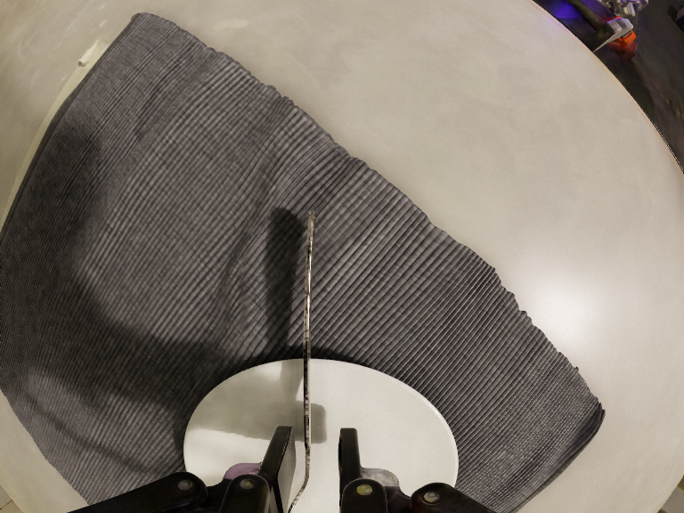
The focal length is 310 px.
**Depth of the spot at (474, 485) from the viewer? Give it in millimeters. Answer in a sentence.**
The camera is separated from the spot at (474, 485) by 134 millimeters.

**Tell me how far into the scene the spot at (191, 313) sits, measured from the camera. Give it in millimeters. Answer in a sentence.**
Measured from the camera, the spot at (191, 313) is 134 millimeters away.

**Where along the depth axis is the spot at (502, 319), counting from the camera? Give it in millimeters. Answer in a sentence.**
In this image, the depth of the spot at (502, 319) is roughly 135 millimeters.

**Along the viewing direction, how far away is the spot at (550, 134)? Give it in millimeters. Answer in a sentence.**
The spot at (550, 134) has a depth from the camera of 140 millimeters.

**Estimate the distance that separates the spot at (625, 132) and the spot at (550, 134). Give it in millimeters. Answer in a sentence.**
Measured point to point, the spot at (625, 132) and the spot at (550, 134) are 83 millimeters apart.

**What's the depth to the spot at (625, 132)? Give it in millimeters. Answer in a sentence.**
The camera sees the spot at (625, 132) at a depth of 140 millimeters.

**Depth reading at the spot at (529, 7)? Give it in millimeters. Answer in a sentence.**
From where the picture was taken, the spot at (529, 7) is about 141 millimeters away.

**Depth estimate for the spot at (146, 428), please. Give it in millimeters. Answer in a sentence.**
Looking through the camera, the spot at (146, 428) is about 134 millimeters away.

